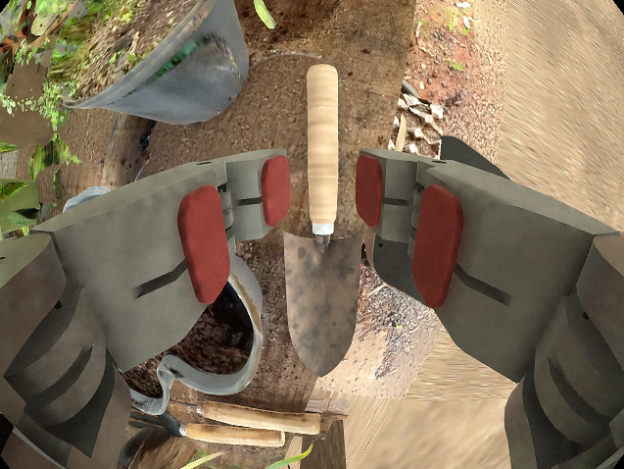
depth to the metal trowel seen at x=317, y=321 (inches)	8.5
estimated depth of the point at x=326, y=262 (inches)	8.2
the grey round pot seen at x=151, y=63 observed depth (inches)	3.4
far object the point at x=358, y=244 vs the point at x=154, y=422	point at x=154, y=422
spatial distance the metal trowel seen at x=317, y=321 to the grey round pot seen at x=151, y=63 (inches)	8.4
